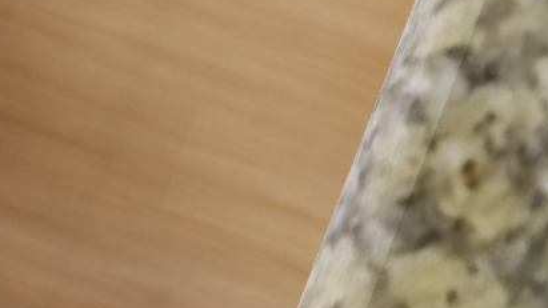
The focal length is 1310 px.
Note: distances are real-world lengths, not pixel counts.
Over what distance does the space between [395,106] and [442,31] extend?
0.67 inches

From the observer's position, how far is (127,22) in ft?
3.708

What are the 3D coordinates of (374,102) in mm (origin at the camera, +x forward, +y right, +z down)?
(1119, 85, -44)

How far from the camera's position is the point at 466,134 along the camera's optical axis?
0.252m

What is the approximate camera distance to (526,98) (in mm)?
251

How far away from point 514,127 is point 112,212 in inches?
35.32

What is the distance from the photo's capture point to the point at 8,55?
113.4 cm

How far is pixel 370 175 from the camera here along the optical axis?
0.838ft

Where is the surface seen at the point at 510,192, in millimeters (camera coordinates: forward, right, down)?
(251, 45, 7)

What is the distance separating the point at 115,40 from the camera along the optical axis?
113.0cm

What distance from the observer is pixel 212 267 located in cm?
112.4

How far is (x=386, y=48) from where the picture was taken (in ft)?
3.673

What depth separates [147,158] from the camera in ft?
3.700

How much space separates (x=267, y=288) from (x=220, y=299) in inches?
1.58

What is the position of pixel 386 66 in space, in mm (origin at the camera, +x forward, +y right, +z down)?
(1119, 95, -75)
